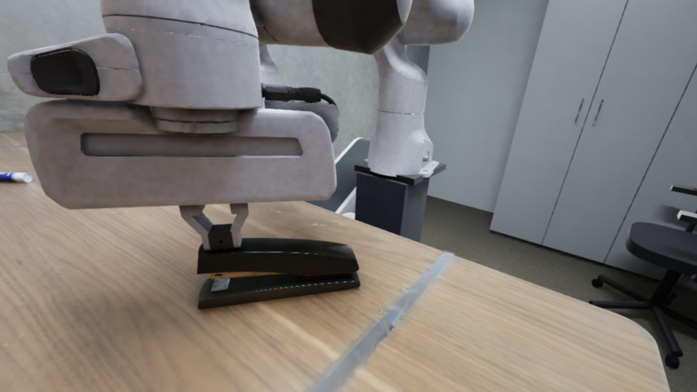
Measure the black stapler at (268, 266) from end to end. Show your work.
Physical size ≈ 13.7 cm
Endpoints: (210, 275), (355, 255)
Size in the image = √((355 - 210)² + (275 - 255)²) = 146 px
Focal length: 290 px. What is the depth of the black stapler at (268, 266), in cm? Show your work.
Depth = focal length · physical size / size in the image = 290 · 13.7 / 146 = 27.2 cm
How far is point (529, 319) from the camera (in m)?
0.29
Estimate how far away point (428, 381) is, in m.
0.22
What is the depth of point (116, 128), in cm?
19.4
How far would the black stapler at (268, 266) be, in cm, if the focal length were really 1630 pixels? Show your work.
Depth = focal length · physical size / size in the image = 1630 · 13.7 / 146 = 153.0 cm
